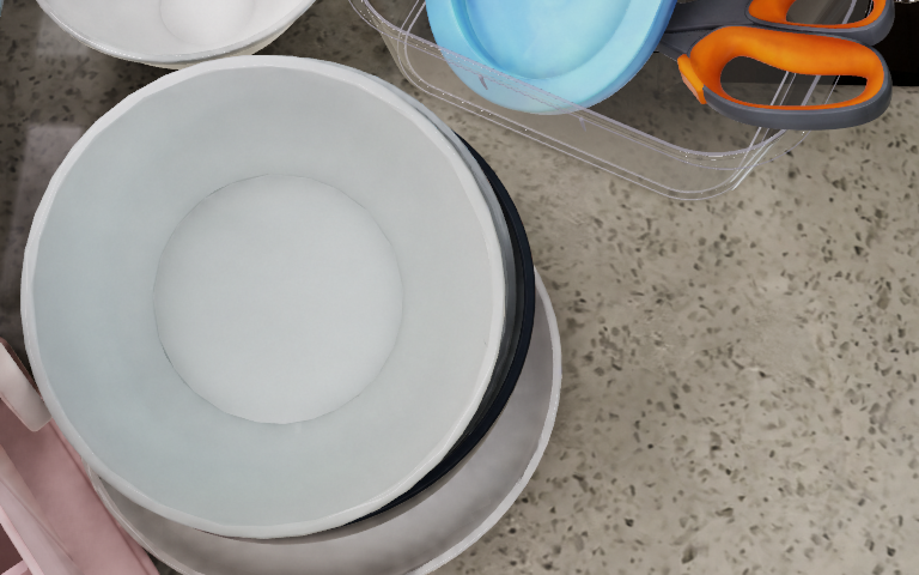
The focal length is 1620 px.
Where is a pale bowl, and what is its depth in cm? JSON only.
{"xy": [229, 304], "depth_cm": 56.0}
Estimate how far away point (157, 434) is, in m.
0.538
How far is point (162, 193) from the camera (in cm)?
55.1
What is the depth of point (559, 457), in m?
0.605
